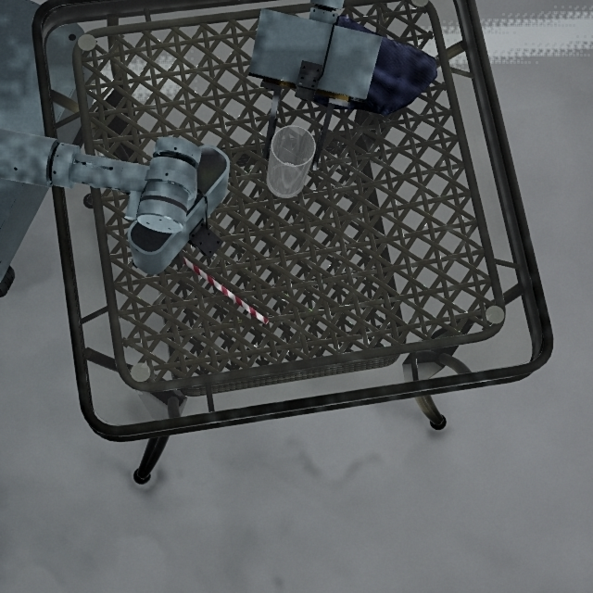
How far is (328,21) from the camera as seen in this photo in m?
1.631

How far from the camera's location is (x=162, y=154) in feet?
4.485

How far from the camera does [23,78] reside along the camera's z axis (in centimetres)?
209.3

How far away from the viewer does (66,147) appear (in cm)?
136.7

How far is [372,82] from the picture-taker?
1783 millimetres

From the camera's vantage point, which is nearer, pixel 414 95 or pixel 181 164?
pixel 181 164

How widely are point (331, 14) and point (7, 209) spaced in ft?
2.221

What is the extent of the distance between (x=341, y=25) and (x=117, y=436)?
2.164ft

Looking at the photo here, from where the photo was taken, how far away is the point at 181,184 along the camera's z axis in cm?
135.2

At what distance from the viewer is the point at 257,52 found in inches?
64.55

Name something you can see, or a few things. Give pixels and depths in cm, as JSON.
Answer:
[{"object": "clear drinking glass", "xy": [292, 160], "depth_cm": 175.5}]

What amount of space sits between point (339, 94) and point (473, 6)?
0.319 meters

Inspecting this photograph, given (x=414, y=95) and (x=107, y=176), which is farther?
(x=414, y=95)

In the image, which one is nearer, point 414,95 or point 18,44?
point 414,95

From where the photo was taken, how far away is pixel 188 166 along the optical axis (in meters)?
1.364

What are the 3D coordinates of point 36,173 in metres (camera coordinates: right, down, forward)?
(-0.277, -0.131, 1.363)

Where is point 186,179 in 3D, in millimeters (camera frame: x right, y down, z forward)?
(-116, -124, 1356)

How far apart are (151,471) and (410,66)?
0.885 m
